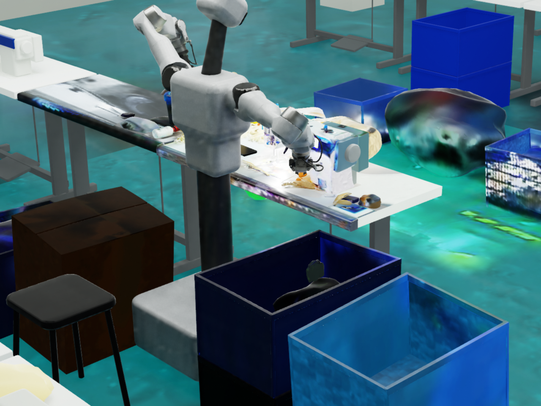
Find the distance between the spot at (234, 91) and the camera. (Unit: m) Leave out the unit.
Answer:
4.12
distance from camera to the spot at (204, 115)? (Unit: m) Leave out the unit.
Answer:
4.20
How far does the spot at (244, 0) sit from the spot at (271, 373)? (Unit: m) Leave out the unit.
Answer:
1.38
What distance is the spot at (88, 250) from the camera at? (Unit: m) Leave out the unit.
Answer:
4.49
